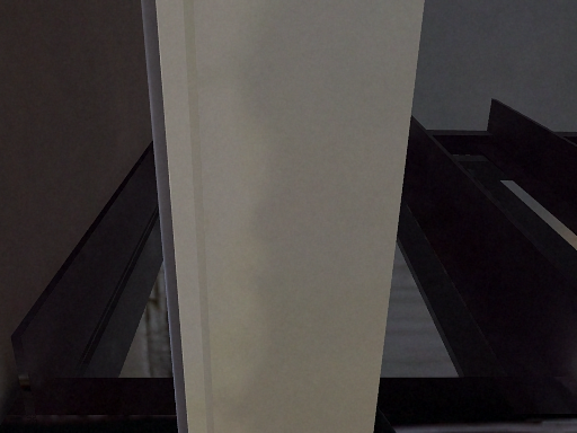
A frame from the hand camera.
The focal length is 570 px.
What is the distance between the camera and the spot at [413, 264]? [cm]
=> 38.2 cm
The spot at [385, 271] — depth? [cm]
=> 6.1 cm
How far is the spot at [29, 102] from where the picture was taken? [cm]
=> 20.0 cm
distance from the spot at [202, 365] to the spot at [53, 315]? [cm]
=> 17.2 cm
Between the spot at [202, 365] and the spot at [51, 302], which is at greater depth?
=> the spot at [51, 302]
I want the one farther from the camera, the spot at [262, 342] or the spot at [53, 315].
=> the spot at [53, 315]
